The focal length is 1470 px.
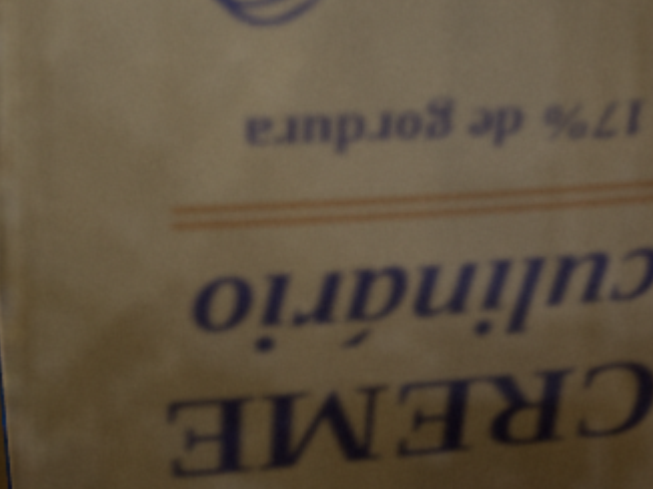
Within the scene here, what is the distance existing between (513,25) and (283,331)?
33 mm

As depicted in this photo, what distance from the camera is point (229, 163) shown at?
118mm

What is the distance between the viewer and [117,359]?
0.415ft

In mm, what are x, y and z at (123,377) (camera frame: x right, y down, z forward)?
(-18, 11, 127)

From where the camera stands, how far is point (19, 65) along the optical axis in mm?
112

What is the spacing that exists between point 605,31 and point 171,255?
0.132 ft

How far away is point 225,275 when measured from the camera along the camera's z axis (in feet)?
0.406

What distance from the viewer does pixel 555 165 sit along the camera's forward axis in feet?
0.409

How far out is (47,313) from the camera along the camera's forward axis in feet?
0.404

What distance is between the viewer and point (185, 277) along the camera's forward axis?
0.404ft

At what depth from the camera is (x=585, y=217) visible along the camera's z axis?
0.128 meters

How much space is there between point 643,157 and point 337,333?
3.1 centimetres

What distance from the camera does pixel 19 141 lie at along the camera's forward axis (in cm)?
11.5

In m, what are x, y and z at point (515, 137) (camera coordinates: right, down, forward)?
(0.016, -0.009, 0.122)

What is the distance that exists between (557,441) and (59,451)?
4.7 centimetres

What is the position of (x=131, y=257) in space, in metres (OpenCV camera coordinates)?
(-0.016, 0.001, 0.121)
